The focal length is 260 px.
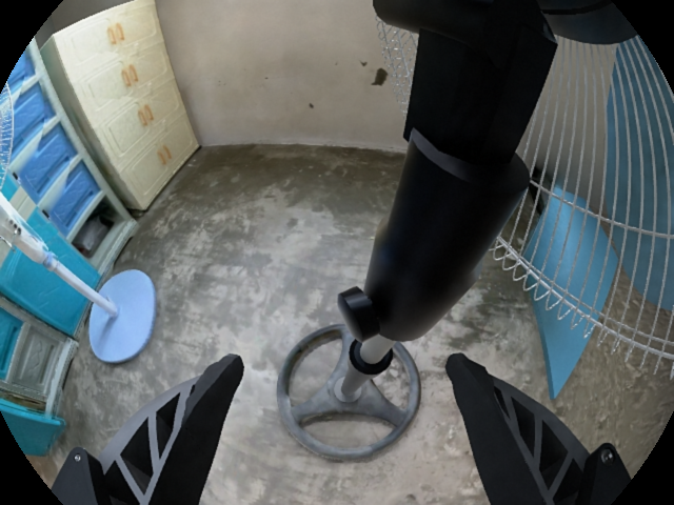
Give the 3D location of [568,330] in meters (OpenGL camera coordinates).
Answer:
(0.948, -0.322, -0.714)

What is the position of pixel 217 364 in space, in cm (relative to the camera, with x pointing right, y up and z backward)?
(-4.1, -3.8, -7.6)

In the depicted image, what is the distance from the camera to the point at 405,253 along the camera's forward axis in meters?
0.092

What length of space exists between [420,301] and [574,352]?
1144mm

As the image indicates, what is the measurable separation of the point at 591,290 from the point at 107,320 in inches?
86.27

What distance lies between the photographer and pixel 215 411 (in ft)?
0.214

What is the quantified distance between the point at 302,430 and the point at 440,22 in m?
0.809

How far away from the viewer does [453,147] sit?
0.205 ft

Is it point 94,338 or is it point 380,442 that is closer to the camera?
point 380,442

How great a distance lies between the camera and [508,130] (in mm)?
54

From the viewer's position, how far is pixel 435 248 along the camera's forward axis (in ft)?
0.265

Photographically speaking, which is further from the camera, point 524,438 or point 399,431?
point 399,431

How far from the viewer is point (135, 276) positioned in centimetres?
87.3

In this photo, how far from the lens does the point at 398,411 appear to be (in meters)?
0.628

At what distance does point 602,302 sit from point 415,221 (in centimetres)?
148.2

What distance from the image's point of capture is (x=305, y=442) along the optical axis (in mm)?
582

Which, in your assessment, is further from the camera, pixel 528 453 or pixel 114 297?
pixel 114 297
